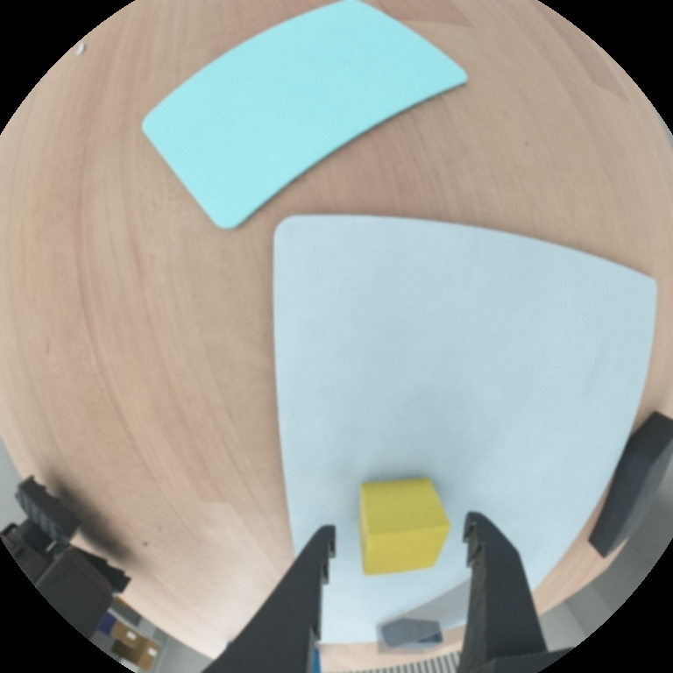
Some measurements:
Please tell me the depth of the light cyan rectangle @ (248,154) as seen from the camera. (Unit: inches) Answer: 2.6 in
Which one is closer up, the spot at (253,398) or the yellow cube @ (389,524)? Answer: the yellow cube @ (389,524)
How much farther than the spot at (549,470) is the spot at (224,591) from the camera (inches)? Answer: 0.9 in
How far is the spot at (403,124) from where the picture was taken (inches)? Answer: 2.6 in
What is the depth value of the spot at (627,320) (inches)? Answer: 2.9 in
Is the spot at (391,565) less than 1 in from the camera? Return a boolean. Answer: false
